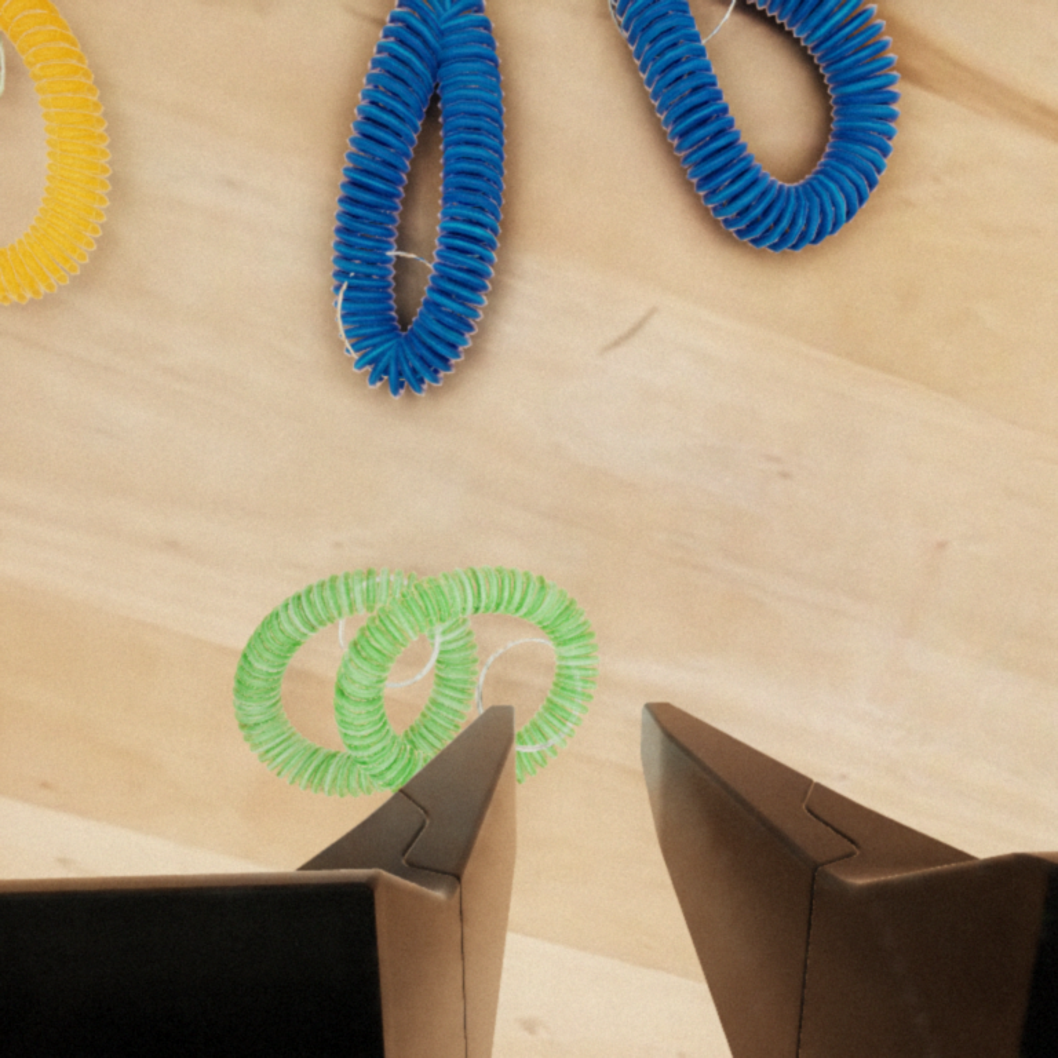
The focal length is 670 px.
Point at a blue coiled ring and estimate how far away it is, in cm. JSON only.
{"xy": [418, 61], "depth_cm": 10.5}
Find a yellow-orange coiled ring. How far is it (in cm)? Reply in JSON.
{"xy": [64, 193], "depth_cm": 10.8}
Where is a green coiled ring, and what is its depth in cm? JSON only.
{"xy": [561, 612], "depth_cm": 12.4}
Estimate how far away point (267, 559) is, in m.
0.131
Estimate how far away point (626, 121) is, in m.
0.116
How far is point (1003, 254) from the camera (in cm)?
12.3
